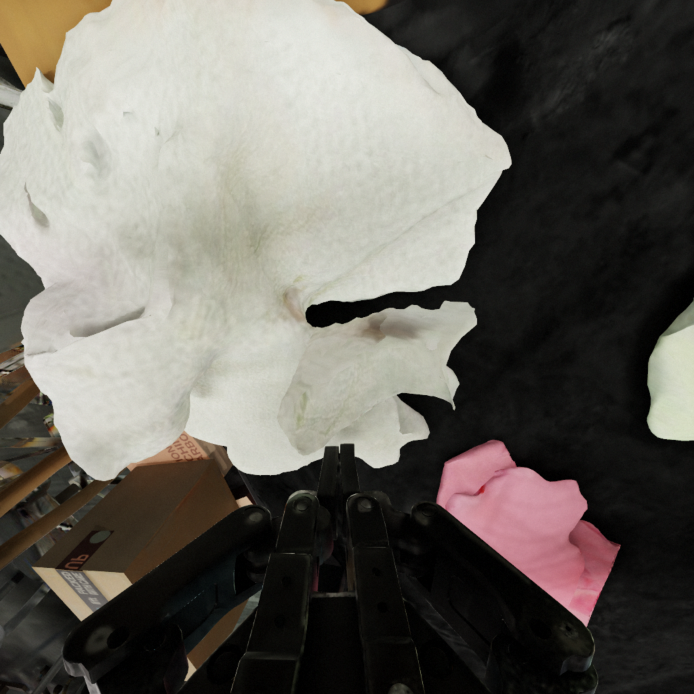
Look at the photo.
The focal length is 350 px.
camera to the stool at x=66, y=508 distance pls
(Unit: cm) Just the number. 102.3
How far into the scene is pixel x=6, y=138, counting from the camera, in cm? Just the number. 19.1
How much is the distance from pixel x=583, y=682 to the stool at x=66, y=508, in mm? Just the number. 1354
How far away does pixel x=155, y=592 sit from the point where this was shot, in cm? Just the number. 9.5
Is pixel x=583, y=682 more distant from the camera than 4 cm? yes
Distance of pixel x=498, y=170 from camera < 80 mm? no
